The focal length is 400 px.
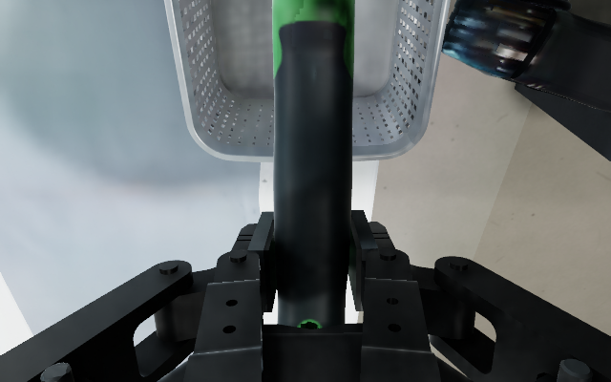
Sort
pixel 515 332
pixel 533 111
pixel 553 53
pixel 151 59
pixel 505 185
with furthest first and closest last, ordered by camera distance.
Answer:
pixel 505 185 → pixel 533 111 → pixel 553 53 → pixel 151 59 → pixel 515 332

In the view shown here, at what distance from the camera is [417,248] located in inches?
50.62

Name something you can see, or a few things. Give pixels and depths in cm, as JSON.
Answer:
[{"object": "garden trowel", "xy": [305, 274], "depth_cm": 12.9}]

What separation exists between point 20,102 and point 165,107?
79mm

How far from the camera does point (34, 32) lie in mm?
201

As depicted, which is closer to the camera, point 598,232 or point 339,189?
point 339,189

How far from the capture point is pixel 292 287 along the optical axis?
0.131m

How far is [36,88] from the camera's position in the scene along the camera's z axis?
0.217m

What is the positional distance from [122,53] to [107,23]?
0.60 inches

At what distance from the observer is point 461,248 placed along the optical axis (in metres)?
1.288

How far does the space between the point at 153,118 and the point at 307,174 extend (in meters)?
0.142

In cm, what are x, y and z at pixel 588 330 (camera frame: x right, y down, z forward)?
(5.8, 2.8, 8.2)

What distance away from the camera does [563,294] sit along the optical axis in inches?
55.49

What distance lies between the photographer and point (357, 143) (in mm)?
182

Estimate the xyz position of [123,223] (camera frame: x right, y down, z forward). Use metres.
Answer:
(-0.121, 0.022, 0.268)

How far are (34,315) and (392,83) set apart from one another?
0.318 meters

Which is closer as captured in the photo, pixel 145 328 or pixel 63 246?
pixel 63 246

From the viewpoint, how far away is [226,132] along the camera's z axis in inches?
7.38
